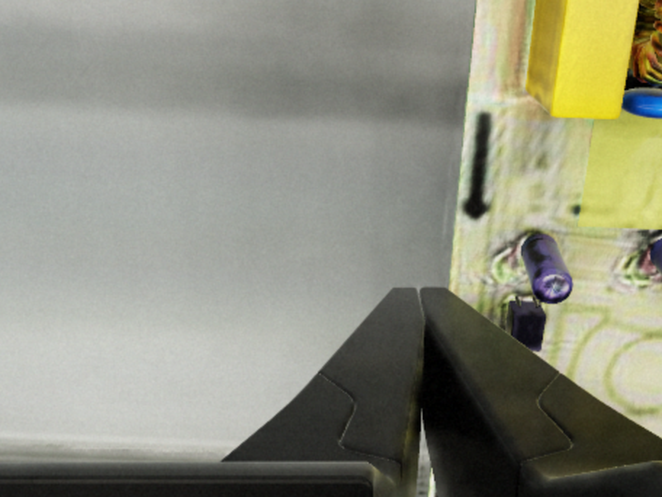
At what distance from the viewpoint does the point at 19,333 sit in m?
0.180

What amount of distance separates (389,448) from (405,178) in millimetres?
103

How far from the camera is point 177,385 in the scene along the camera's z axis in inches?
7.27

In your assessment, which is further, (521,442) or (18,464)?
(521,442)

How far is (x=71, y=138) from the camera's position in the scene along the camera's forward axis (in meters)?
0.159

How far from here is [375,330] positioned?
8.9cm

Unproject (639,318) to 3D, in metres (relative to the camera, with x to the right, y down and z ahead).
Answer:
(0.047, 0.011, 0.106)

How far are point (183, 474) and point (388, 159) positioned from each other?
0.125m

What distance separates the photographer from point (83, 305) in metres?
0.176

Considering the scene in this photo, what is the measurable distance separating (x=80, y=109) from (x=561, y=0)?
4.47 inches

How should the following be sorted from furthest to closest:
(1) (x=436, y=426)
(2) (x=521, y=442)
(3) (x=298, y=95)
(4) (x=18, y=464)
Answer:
(3) (x=298, y=95)
(1) (x=436, y=426)
(2) (x=521, y=442)
(4) (x=18, y=464)

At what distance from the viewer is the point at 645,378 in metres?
0.110

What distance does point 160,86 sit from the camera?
152 millimetres

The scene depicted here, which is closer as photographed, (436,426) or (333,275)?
(436,426)

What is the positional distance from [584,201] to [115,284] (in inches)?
4.59

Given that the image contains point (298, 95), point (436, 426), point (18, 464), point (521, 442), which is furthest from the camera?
point (298, 95)

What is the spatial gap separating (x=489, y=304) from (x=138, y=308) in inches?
3.92

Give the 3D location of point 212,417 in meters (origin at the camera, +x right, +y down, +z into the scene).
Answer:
(-0.031, 0.044, 0.188)

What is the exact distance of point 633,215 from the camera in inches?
3.90

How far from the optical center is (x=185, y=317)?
0.578ft

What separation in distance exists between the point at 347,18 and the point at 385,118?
0.076 feet

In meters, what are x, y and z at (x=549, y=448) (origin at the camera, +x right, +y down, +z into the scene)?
(0.019, 0.017, 0.061)
